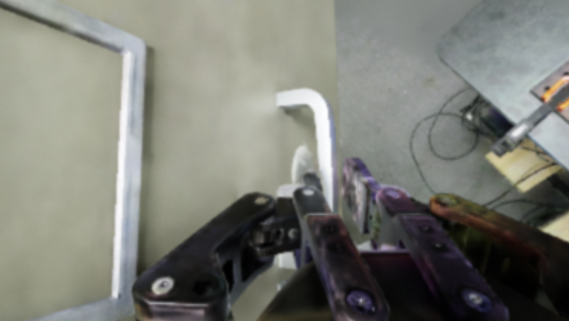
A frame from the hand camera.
Query: How far away from the viewer does the spot at pixel (258, 91) sit?
1: 168 millimeters
2: 37 millimeters
3: 356 millimeters
4: 79 millimeters
Result: 1
Query: Along the viewing direction, how far away is the spot at pixel (289, 172)?
1: 190 millimeters
2: 123 millimeters
Result: 1
Query: the spot at pixel (55, 46) or the spot at pixel (485, 43) nearer to camera
1: the spot at pixel (485, 43)
2: the spot at pixel (55, 46)
Result: 2
Query: What's the spatial distance between the spot at pixel (258, 91) and the spot at pixel (485, 43)?
1: 454 millimeters
2: 102 millimeters
3: 216 millimeters
Result: 1
Query: In the actual world, the spot at pixel (55, 46) is how far from the spot at pixel (425, 314)?
1: 115 millimeters
2: 390 millimeters
3: 173 millimeters
4: 259 millimeters
Result: 1
Query: What is the distance between the camera and the spot at pixel (397, 255)?
1: 46 millimeters
2: 98 millimeters
3: 22 millimeters
Result: 2
Query: Tell me if the spot at pixel (425, 314) is beyond 50 millimeters from the camera.
1: No
2: Yes
Result: 2
